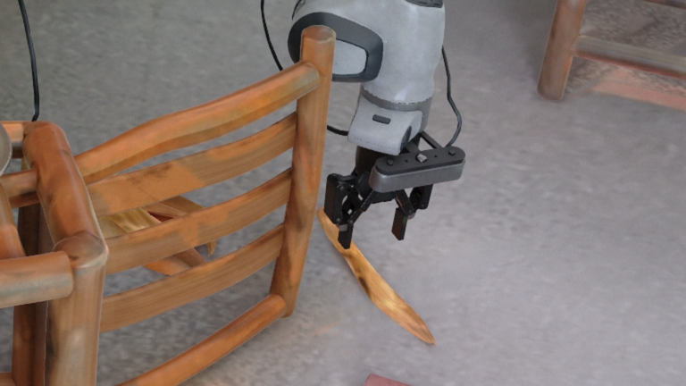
The surface at x=295, y=121 appears at a camera distance of one hundred eighty-three centimetres.
The camera sees the wooden chair at x=68, y=286 at a depth of one hundred forty-one centimetres.
The long golden husk at x=370, y=283 sits deeper in the scene than the surface at x=101, y=160, by forty-eight centimetres.
